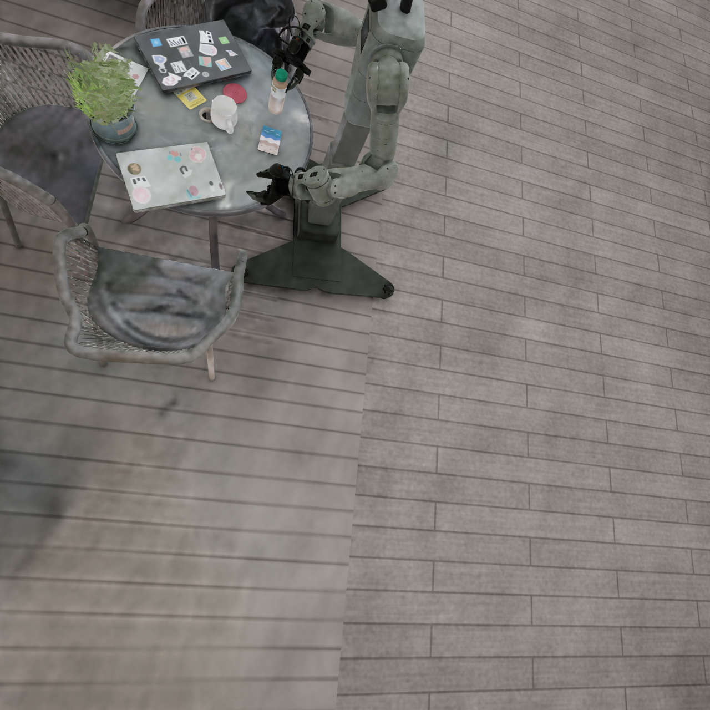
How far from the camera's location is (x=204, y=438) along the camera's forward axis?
7.071 feet

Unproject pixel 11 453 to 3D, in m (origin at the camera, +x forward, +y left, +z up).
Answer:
(1.922, 1.399, -0.401)

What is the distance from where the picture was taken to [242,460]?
85.78 inches

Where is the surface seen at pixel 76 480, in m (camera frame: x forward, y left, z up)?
(1.965, 1.160, -0.524)

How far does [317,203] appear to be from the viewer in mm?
1448

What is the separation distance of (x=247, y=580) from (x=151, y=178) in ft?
5.467

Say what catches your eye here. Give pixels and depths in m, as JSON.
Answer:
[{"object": "black laptop", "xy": [167, 60], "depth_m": 1.740}, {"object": "silver laptop", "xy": [150, 191], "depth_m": 1.601}, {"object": "potted green plant", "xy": [100, 86], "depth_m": 1.423}, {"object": "white mug", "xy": [221, 110], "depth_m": 1.766}, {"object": "chair", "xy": [46, 160], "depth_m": 1.846}]

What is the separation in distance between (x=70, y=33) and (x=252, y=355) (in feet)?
6.417

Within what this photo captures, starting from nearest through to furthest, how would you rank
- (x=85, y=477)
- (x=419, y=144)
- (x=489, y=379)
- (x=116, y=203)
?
(x=85, y=477) < (x=116, y=203) < (x=489, y=379) < (x=419, y=144)

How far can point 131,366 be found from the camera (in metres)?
2.140

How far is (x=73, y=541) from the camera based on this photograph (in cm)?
190.8

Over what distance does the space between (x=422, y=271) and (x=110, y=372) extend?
170.9 cm

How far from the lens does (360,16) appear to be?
10.166 ft

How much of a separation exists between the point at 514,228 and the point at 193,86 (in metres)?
2.074

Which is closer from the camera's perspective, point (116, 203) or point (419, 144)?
point (116, 203)

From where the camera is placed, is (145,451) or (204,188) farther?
(145,451)

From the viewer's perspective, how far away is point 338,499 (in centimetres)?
226.4

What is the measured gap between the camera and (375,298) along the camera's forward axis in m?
2.600
